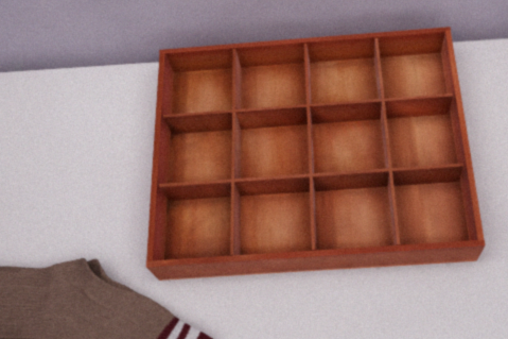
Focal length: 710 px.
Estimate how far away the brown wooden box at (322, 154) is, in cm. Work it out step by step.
Actual span ≈ 34.8 cm
Opposite edges: (152, 167), (468, 143)
Span in the image = √((468 - 152)² + (167 - 143)²) = 317 px
Distance from the camera = focal length × actual span / span in the image = 710 × 34.8 / 317 = 77.9 cm
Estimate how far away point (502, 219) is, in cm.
77.6
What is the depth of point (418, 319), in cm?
73.4
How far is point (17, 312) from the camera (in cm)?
75.8
